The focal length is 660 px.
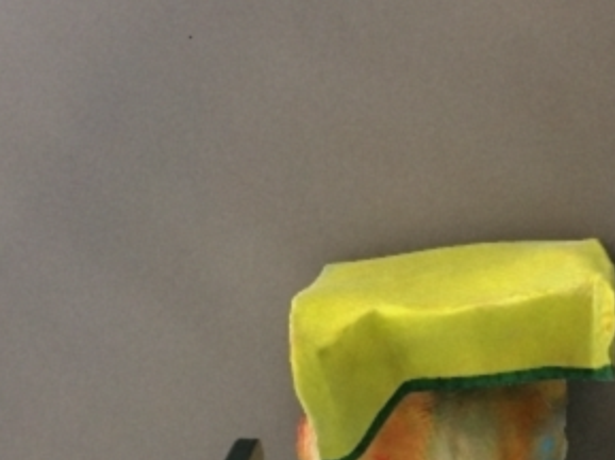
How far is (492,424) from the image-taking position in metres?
0.15

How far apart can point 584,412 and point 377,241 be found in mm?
77

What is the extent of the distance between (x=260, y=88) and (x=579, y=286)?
96mm

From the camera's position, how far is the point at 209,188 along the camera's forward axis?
0.18m

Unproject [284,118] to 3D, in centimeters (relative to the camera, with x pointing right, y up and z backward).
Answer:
(-0.7, 2.9, -17.3)

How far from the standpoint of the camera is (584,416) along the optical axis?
0.17 m

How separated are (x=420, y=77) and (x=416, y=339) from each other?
2.67 inches

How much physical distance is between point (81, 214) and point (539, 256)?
13.0 cm

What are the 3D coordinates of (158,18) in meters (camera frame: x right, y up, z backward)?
(-0.043, 0.058, -0.175)

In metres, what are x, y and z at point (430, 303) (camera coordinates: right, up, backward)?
(0.025, -0.015, -0.135)

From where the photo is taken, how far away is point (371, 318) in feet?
0.45

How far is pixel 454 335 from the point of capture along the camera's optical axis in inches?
5.26

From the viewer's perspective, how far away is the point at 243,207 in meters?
0.18

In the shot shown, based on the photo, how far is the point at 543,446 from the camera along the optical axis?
0.496ft

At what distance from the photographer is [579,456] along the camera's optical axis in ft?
0.57

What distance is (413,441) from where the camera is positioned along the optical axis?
0.508 ft
